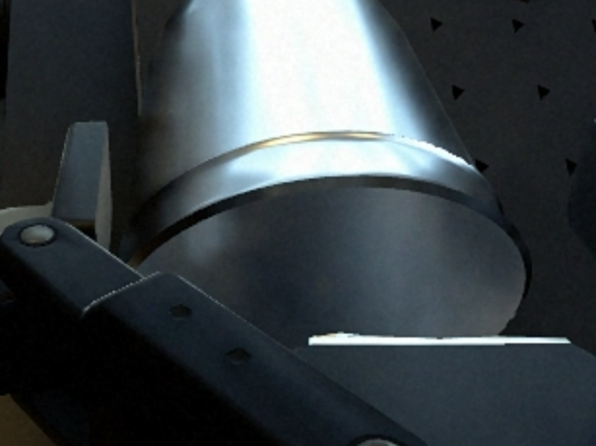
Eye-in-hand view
The depth of the spot at pixel (208, 173) minus the depth of the spot at pixel (573, 414) comes out to 5 centimetres.
Between the spot at pixel (362, 315) and the spot at pixel (338, 31), the one that lies farther from the camera is the spot at pixel (362, 315).
Along the camera's viewing axis, the spot at pixel (303, 194) is 22 centimetres out.
In this image, the depth of the spot at pixel (515, 202) is roughly 24 centimetres.
The depth of the spot at pixel (356, 254) is 21 centimetres.
In the real scene, the spot at pixel (515, 202) and the spot at pixel (338, 31) are separated by 9 centimetres, point to point.
The spot at pixel (362, 315) lies at a distance from the spot at pixel (303, 194) of about 3 centimetres.
From the spot at pixel (356, 254) to the spot at pixel (208, 173) it is 7 centimetres.
